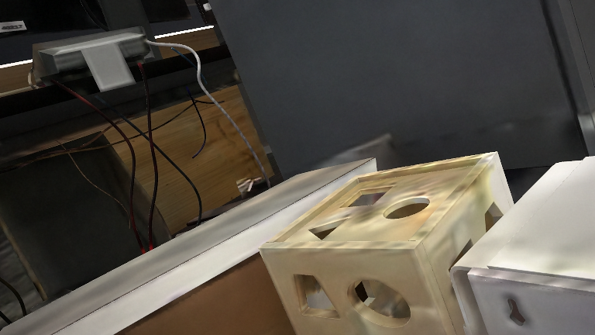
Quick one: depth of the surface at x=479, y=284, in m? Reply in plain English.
Close to 0.177 m.
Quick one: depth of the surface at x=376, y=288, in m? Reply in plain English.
That's 0.398 m.
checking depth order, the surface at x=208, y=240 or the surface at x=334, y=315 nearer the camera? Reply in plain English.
The surface at x=334, y=315, by the look of it.
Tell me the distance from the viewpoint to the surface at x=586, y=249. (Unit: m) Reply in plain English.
I'd say 0.162 m.
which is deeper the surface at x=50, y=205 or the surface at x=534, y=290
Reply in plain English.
The surface at x=50, y=205 sits farther back.
